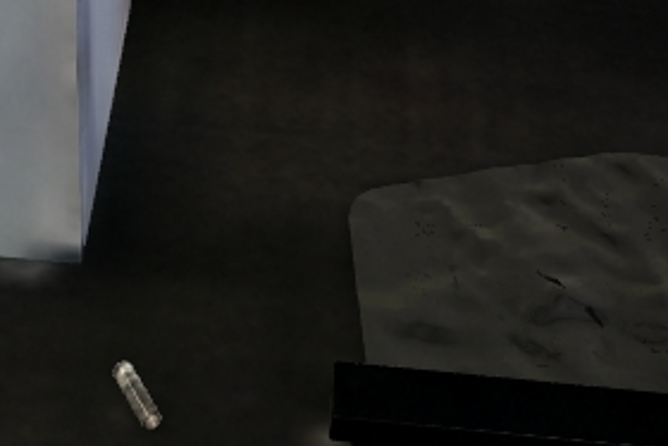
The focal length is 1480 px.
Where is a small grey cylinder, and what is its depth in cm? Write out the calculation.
Location: (146, 409)
Edge pixels: (118, 362), (154, 426)
Span in pixels = sqrt((154 - 118)**2 + (426 - 362)**2) = 73 px
True span ~ 6.0 cm
Distance from the camera = focal length * true span / span in pixels = 1480 * 6.0 / 73 = 121.6 cm
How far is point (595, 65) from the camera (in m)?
1.45
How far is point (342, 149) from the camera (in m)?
1.35
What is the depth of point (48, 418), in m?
1.14
